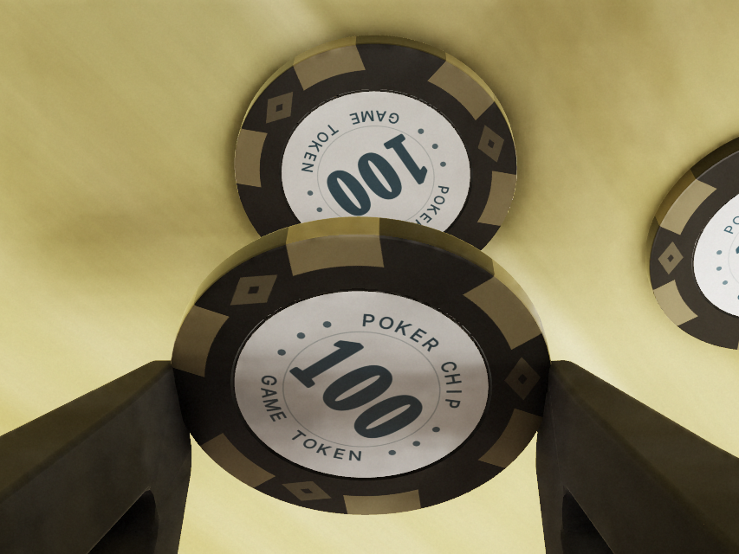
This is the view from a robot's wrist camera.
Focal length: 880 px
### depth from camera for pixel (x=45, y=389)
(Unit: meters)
Pixel (x=45, y=389) is at a depth of 0.157 meters.

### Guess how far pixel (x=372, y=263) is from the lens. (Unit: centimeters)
Pixel (x=372, y=263) sits 8.4 centimeters from the camera.

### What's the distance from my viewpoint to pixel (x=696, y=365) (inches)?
Relative to the camera, pixel (x=696, y=365) sits at a depth of 5.9 inches.

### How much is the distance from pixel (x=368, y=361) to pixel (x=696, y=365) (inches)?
The Euclidean distance from pixel (x=368, y=361) to pixel (x=696, y=365) measures 3.2 inches.

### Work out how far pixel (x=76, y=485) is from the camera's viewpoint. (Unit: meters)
Measured from the camera, pixel (x=76, y=485) is 0.066 meters away.

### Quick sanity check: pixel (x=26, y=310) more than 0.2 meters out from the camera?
No

